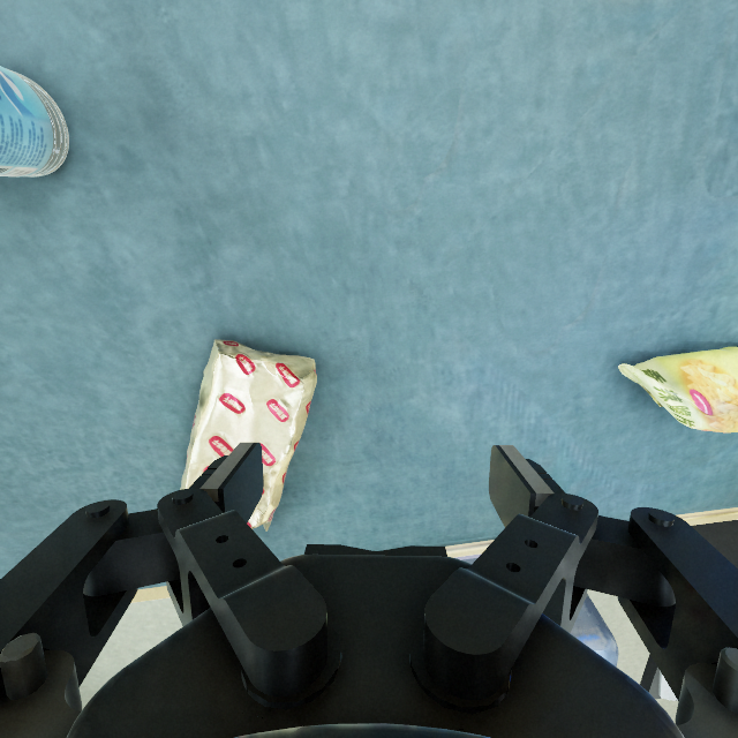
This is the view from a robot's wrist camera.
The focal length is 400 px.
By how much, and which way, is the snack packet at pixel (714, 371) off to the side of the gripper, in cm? 25.1 centimeters to the right
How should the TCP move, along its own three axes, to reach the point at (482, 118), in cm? 6.5 centimeters to the right, 16.7 centimeters up and 12.8 centimeters forward
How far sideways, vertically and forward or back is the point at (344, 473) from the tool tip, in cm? 2.8 centimeters to the left, 9.6 centimeters down and 17.8 centimeters forward
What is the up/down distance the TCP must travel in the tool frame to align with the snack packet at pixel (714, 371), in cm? 0.4 centimeters up
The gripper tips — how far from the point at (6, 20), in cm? 29.9 centimeters
